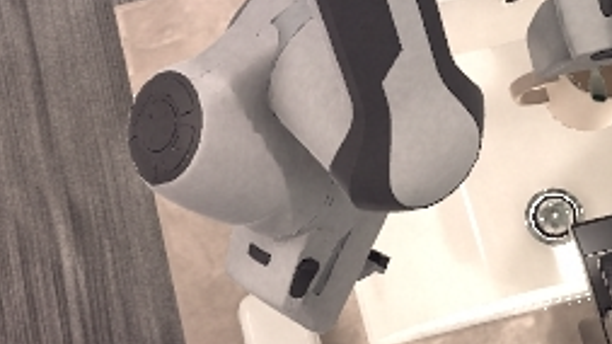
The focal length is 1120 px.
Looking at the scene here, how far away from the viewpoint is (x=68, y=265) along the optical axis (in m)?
1.89

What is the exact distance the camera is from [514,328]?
40.75 inches

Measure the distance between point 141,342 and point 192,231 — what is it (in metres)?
0.83

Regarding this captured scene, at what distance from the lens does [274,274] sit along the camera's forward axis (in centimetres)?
78.6

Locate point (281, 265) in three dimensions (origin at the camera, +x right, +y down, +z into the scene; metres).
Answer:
(-0.017, 0.065, 0.781)

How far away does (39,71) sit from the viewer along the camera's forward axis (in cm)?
196.9

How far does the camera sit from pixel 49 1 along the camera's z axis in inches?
78.50

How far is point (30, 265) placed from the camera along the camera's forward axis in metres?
1.90

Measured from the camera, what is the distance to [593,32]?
0.77 meters

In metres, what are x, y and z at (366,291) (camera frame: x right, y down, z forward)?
(0.057, 0.113, 1.066)

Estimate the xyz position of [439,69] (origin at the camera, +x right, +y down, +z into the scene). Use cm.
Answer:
(7.2, -5.6, 61.1)

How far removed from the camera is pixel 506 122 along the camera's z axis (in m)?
1.21

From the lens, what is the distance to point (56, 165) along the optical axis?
1931mm
